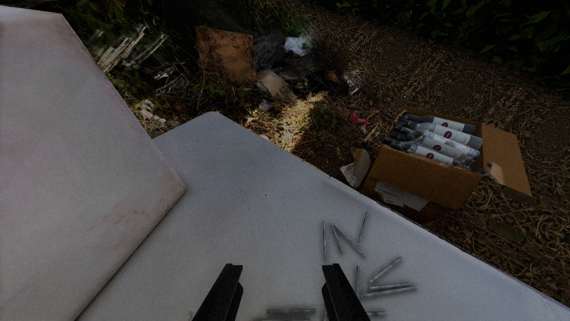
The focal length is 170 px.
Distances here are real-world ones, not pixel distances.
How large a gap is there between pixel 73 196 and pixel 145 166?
2.14 inches

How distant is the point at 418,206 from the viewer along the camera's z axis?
2.580ft

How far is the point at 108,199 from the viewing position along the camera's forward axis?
0.151 m

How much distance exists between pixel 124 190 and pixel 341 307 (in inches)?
7.97

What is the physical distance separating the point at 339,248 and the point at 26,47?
0.907 ft

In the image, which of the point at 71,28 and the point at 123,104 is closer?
the point at 71,28

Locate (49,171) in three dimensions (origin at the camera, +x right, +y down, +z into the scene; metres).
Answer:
(-0.158, 0.008, 0.114)

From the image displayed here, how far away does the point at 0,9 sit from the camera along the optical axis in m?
0.103

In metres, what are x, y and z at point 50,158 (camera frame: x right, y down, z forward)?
(-0.156, -0.001, 0.113)

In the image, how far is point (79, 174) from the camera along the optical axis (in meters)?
0.129

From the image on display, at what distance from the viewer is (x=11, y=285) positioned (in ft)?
0.364

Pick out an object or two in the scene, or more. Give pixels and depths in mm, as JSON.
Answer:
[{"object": "thin metal rod", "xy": [308, 310], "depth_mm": 152}, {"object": "curved flattened debris", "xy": [359, 158], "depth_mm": 1184}]

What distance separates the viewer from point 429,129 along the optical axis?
72.8 centimetres

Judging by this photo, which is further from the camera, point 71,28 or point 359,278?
point 359,278

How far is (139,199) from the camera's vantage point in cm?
17.8

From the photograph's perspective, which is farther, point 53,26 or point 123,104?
point 123,104

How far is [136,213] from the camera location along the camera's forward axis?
0.179 m

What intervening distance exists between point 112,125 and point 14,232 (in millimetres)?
87
